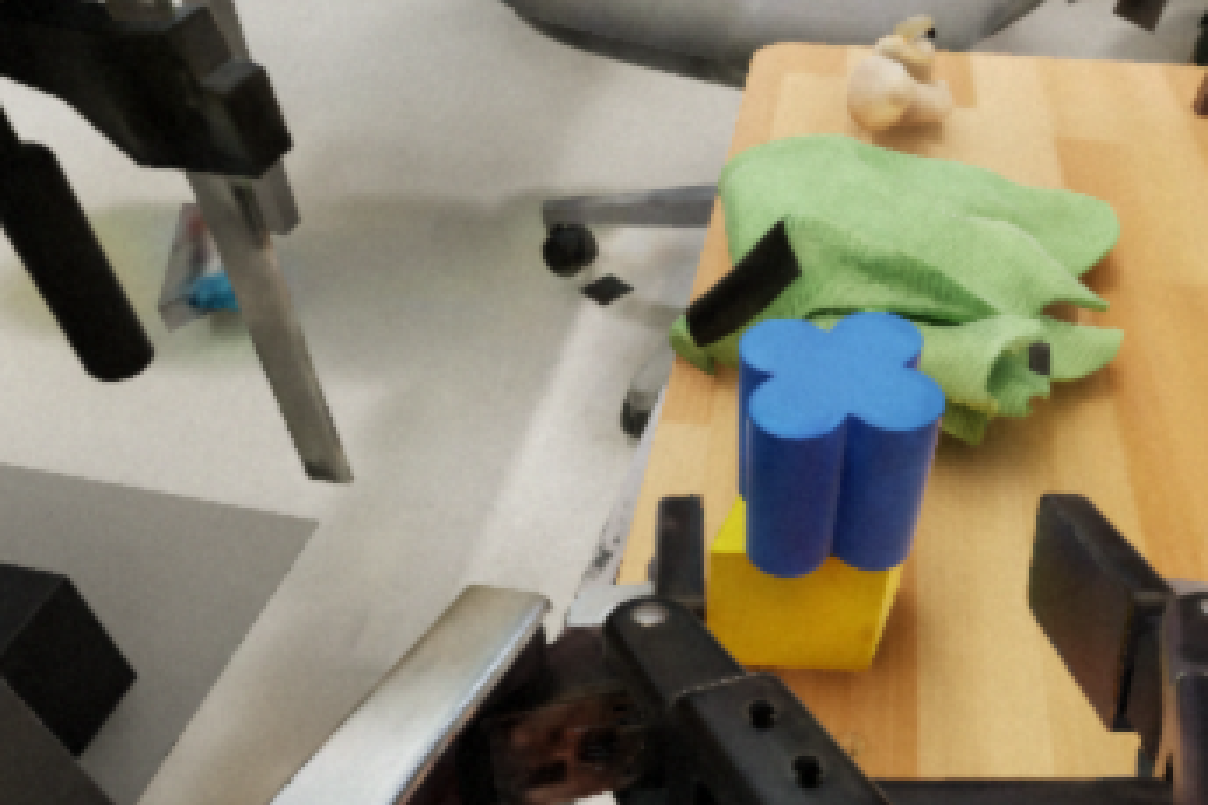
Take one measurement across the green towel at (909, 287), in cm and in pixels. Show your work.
True span ≈ 12.6 cm
Edges: (725, 237), (1120, 345)
Span in pixels = √((1120 - 725)² + (345 - 237)²) = 409 px
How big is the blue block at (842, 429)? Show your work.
True span ≈ 4.9 cm
Edges: (842, 318), (842, 560)
Span in pixels = 560 - 318 = 242 px
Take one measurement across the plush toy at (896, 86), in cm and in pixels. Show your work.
True span ≈ 3.7 cm
Edges: (884, 39), (906, 125)
Span in pixels = √((906 - 884)² + (125 - 39)²) = 89 px
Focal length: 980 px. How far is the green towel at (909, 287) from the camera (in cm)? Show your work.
Depth = focal length × true span / span in pixels = 980 × 12.6 / 409 = 30.2 cm
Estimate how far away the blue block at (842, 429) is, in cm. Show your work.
Depth = focal length × true span / span in pixels = 980 × 4.9 / 242 = 19.8 cm
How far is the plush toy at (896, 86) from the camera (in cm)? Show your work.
Depth = focal length × true span / span in pixels = 980 × 3.7 / 89 = 40.7 cm
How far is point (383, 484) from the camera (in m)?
1.072
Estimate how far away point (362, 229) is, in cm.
143.6
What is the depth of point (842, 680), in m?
0.233
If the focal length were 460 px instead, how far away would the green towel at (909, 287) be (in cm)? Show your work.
Depth = focal length × true span / span in pixels = 460 × 12.6 / 409 = 14.2 cm
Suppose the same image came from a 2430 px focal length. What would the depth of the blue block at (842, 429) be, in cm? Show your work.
Depth = focal length × true span / span in pixels = 2430 × 4.9 / 242 = 49.2 cm
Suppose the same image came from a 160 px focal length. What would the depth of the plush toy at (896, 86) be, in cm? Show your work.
Depth = focal length × true span / span in pixels = 160 × 3.7 / 89 = 6.7 cm
